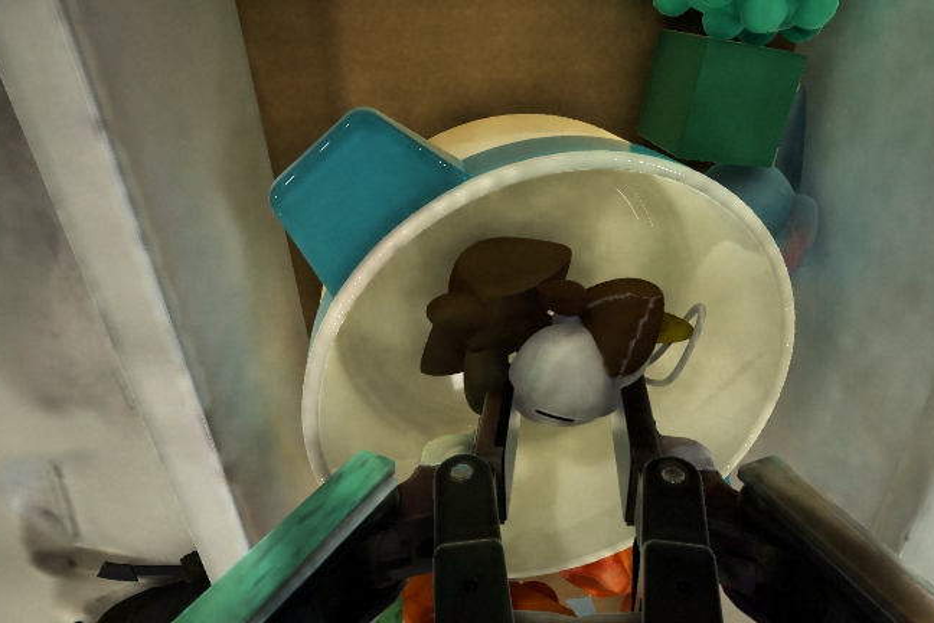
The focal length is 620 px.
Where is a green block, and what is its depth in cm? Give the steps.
Pixel: (735, 82)
Endpoints: (647, 87), (788, 115)
Size in pixels = sqrt((788 - 647)^2 + (115 - 87)^2) = 144 px
Actual size: about 3.9 cm
Distance from the camera = focal length * actual size / size in pixels = 620 * 3.9 / 144 = 16.8 cm
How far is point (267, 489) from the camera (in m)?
0.153
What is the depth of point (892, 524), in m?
0.144
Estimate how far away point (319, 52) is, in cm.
15.4
